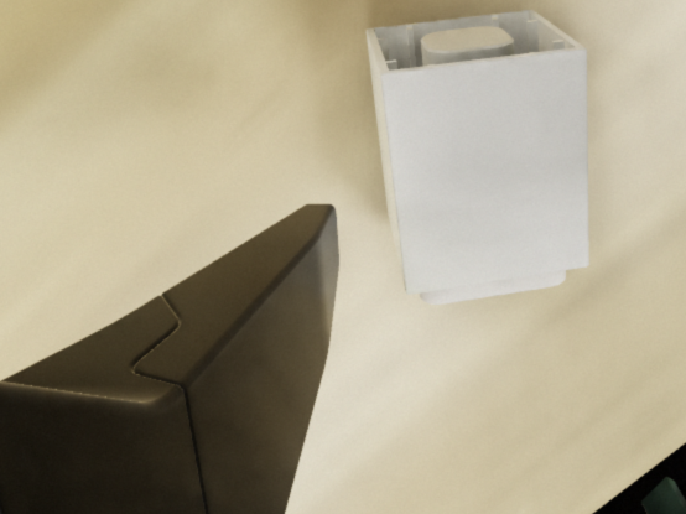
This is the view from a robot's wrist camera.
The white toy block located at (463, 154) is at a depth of 0.12 m.
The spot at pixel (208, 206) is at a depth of 0.16 m.
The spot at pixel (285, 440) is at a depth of 0.09 m.
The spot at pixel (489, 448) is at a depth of 0.19 m.
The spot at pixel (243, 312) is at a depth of 0.08 m.
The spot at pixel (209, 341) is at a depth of 0.07 m.
